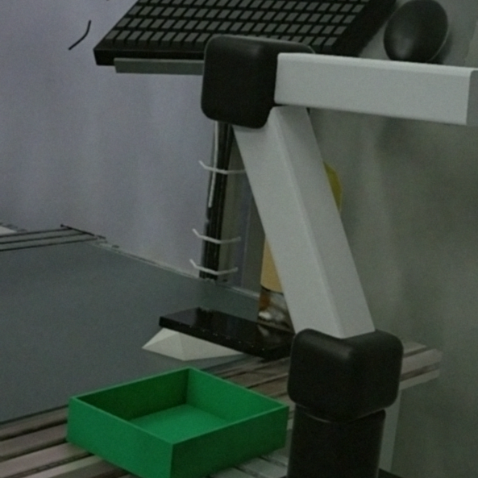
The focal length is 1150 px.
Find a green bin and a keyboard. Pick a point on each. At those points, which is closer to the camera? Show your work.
Green bin: at (172, 408), depth: about 95.9 cm
Keyboard: at (343, 14), depth: about 110.4 cm
Comparison: 95.9 < 110.4
Closer: green bin
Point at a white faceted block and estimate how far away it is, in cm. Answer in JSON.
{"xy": [186, 349], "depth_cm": 108.3}
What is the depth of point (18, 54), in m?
1.61
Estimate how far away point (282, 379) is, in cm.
107.4
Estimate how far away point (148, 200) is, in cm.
148.7
